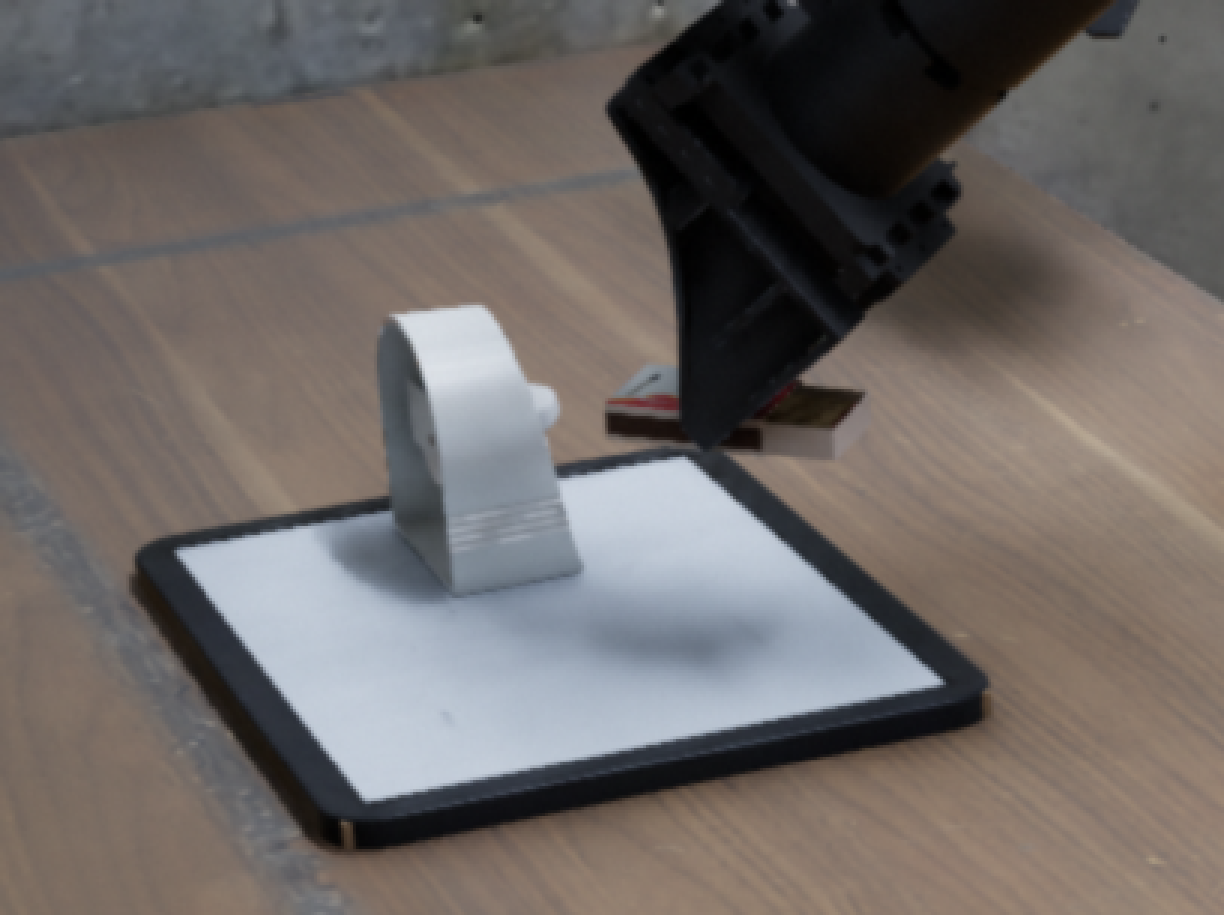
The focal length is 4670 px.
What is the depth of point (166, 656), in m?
1.550
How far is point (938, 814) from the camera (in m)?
1.390
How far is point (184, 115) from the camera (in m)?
2.222
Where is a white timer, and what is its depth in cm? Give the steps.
Location: (441, 411)
Opposite edges: (452, 308), (494, 588)
Span in pixels = √((494 - 452)² + (588 - 308)²) = 283 px
True span ≈ 9.5 cm
Distance from the camera = focal length × true span / span in pixels = 4670 × 9.5 / 283 = 156.8 cm
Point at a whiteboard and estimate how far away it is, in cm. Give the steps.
Location: (692, 683)
Opposite edges: (221, 702), (876, 583)
Span in pixels = √((876 - 221)² + (702 - 583)²) = 666 px
True span ≈ 21.9 cm
Distance from the camera = focal length × true span / span in pixels = 4670 × 21.9 / 666 = 153.6 cm
